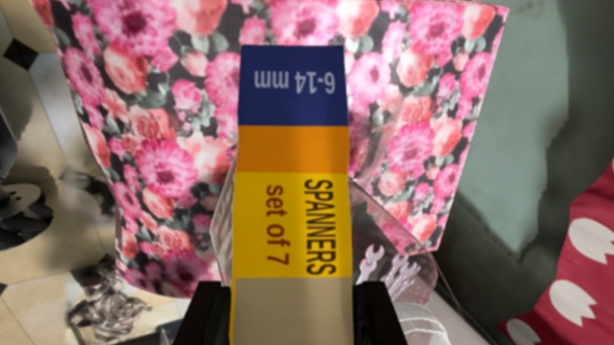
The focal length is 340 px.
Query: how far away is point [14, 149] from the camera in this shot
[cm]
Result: 67.9 cm
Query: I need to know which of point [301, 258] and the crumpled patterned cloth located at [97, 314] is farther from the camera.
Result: the crumpled patterned cloth located at [97, 314]
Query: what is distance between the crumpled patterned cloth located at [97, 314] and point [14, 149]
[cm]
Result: 61.4 cm
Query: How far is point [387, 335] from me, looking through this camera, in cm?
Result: 8.3 cm
